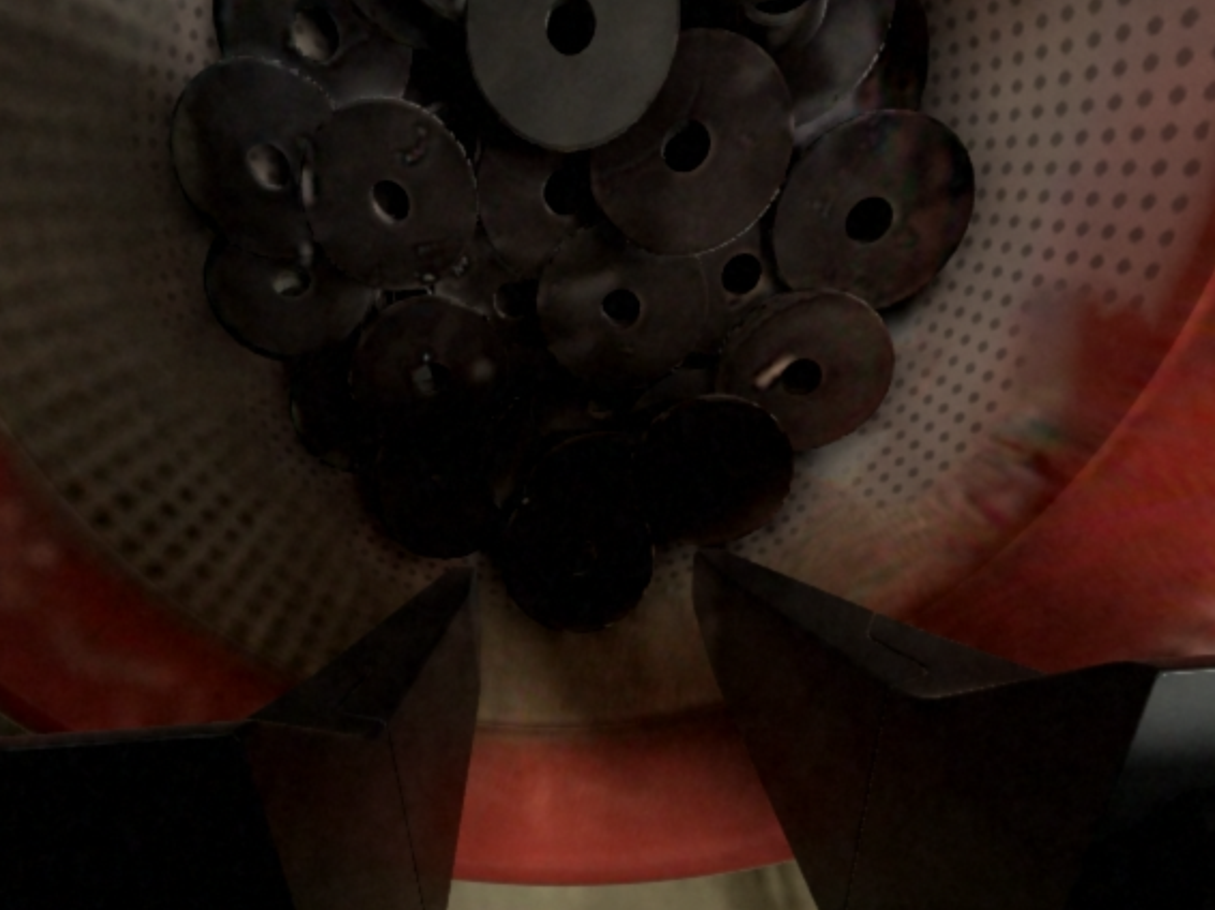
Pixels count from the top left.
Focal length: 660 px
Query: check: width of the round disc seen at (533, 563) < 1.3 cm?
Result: no
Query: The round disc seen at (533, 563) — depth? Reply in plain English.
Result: Looking through the camera, the round disc seen at (533, 563) is about 13 cm away.
